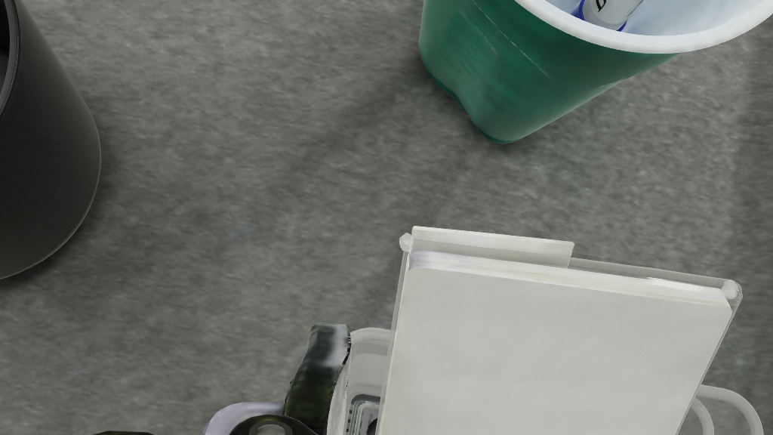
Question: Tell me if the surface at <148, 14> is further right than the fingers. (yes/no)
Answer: No.

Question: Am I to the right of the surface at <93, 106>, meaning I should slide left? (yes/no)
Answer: Yes.

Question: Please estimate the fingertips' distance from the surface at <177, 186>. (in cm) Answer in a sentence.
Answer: The surface at <177, 186> is located 16.1 centimetres from the end effector's fingertips.

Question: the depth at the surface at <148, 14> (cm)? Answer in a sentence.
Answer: The surface at <148, 14> has a depth from the camera of 29.3 centimetres.

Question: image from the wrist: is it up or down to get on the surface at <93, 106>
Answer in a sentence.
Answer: To be aimed dead at the surface at <93, 106>, I should move in my camera view up.

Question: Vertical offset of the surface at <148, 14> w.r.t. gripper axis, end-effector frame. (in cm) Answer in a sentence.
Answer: In gripper coordinates, the vertical delta from the gripper's pointing axis to the surface at <148, 14> is 6.3 centimetres up.

